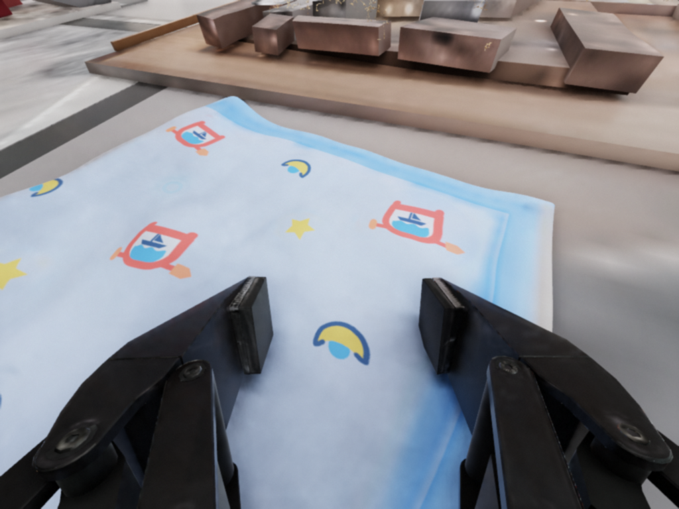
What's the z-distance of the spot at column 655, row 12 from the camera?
I'd estimate 353 millimeters.
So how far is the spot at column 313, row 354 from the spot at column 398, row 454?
40 millimeters
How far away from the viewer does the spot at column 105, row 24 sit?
It's about 422 millimeters away.
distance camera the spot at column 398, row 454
Around 76 millimeters.
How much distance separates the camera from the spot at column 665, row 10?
349 millimeters from the camera.
